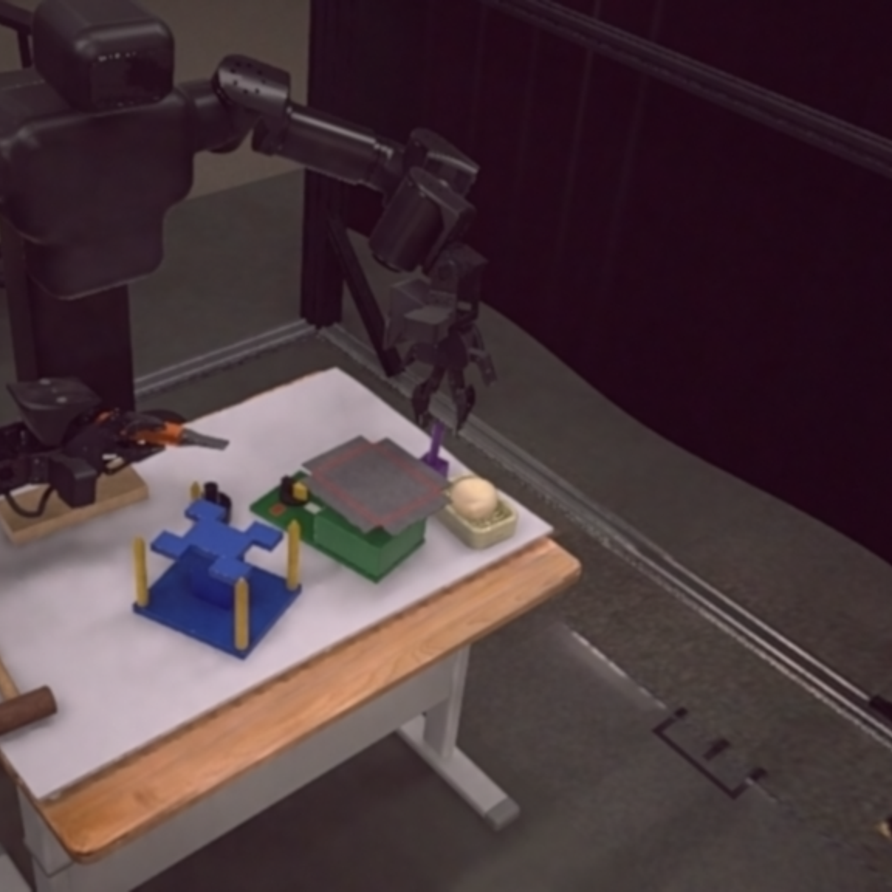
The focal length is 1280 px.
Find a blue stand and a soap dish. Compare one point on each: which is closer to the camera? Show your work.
Blue stand: pixel (202, 589), depth ≈ 163.9 cm
Soap dish: pixel (451, 521), depth ≈ 180.5 cm
Comparison: 163.9 < 180.5
Answer: blue stand
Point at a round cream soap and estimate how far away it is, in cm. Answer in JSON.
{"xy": [482, 493], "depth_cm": 179.8}
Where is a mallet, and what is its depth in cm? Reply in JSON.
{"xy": [34, 708], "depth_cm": 146.9}
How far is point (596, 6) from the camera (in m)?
2.835
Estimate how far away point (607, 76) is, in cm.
285.5
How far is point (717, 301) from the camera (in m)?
2.798
